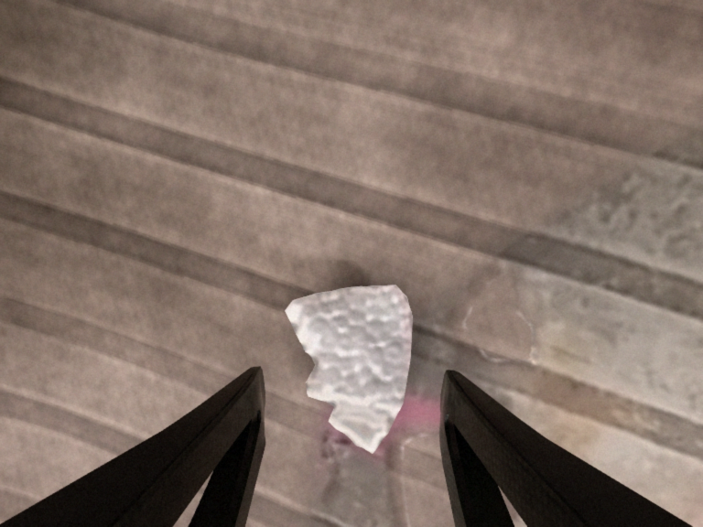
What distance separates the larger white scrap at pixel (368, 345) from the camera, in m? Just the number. 0.102
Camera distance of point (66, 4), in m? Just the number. 0.116
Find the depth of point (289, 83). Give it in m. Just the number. 0.113
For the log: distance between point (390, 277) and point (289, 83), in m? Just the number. 0.080
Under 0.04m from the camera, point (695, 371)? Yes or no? no
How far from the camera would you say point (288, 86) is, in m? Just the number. 0.114
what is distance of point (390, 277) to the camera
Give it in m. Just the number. 0.114
